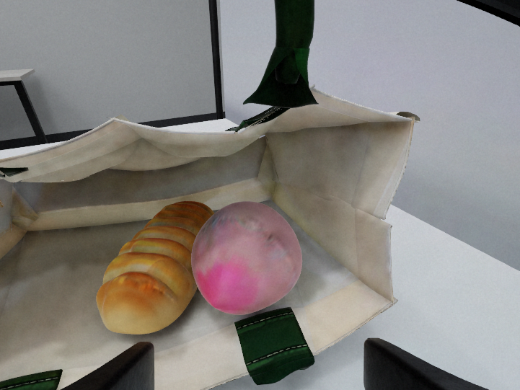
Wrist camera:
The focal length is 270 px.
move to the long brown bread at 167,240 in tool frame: left by 0.065 m, then up by 0.034 m, then forward by 0.101 m
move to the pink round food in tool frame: left by 0.004 m, then up by 0.041 m, then forward by 0.050 m
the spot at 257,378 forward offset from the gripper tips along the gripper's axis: 0.045 m
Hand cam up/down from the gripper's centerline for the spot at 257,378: down
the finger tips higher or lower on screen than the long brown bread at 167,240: lower
